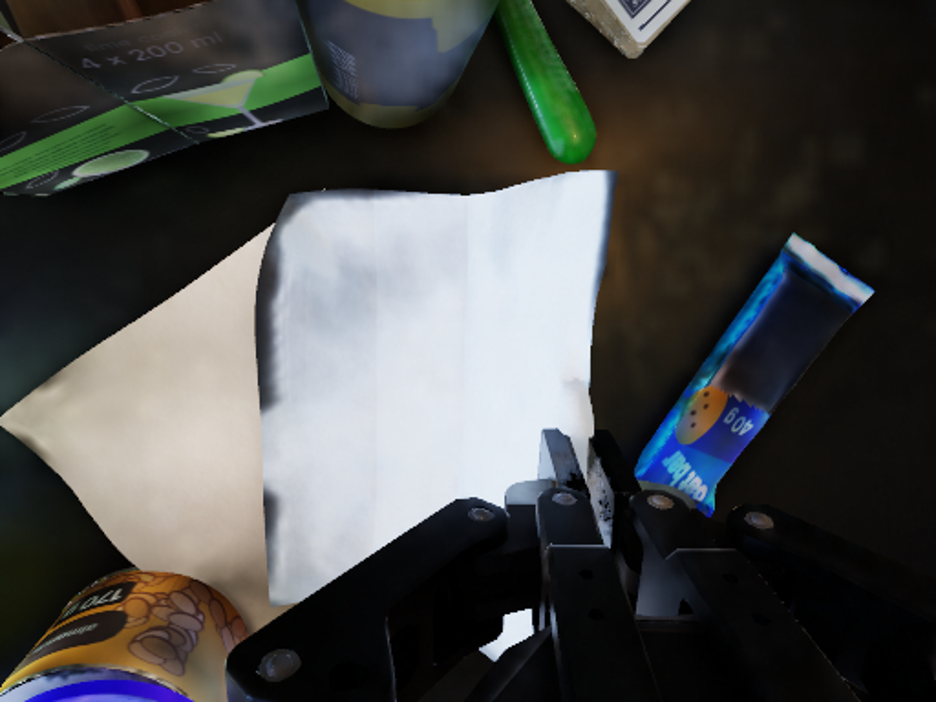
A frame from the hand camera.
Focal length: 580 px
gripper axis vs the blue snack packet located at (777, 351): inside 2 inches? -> No.
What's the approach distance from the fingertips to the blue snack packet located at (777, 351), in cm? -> 10.3 centimeters.
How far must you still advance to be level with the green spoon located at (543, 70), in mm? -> 104 millimeters.
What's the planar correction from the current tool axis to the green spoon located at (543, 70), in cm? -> 0.1 centimeters to the right, 12.1 centimeters up.
